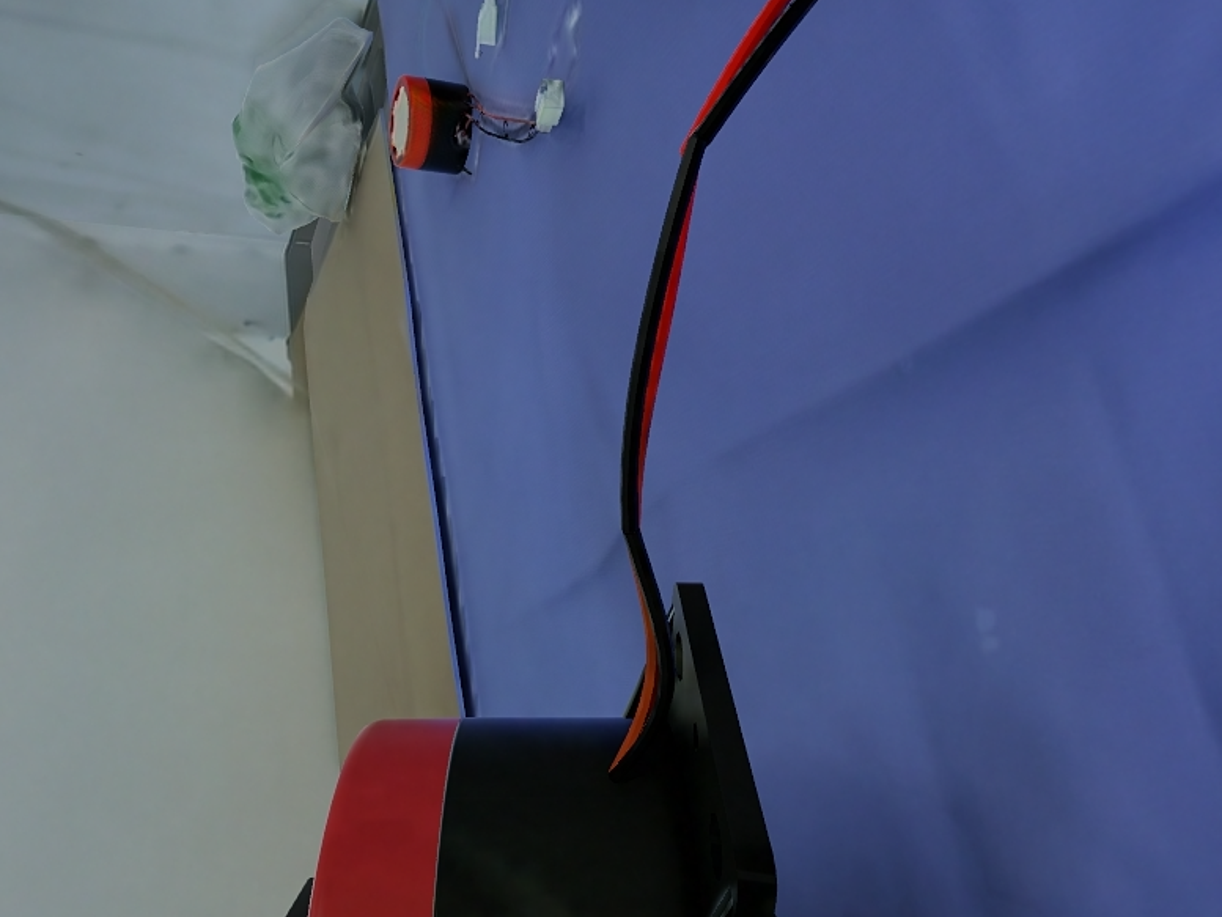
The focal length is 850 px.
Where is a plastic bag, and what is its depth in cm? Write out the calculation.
Position in the image: (282, 106)
Edges: (287, 232), (305, 40)
Size in pixels = √((305 − 287)² + (232 − 40)²) = 193 px
Physical size ≈ 16.6 cm
Distance from the camera = focal length × physical size ÷ size in pixels = 850 × 16.6 ÷ 193 = 73.1 cm
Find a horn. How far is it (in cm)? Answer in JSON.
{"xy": [438, 148], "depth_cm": 50.6}
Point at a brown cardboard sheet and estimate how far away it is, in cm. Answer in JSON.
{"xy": [411, 609], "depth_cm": 62.5}
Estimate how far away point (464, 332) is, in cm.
53.4
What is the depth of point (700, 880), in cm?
8.2
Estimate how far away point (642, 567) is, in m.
0.077
